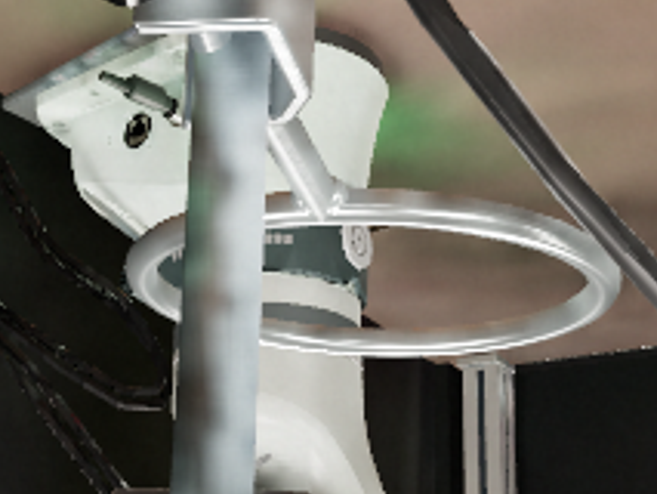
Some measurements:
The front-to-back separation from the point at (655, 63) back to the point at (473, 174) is sixteen centimetres.
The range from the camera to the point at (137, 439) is one hundred six centimetres.
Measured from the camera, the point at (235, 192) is sixteen centimetres away.
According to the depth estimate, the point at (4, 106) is ninety-five centimetres from the camera.
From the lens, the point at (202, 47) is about seventeen centimetres away.
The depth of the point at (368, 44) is ninety-two centimetres.
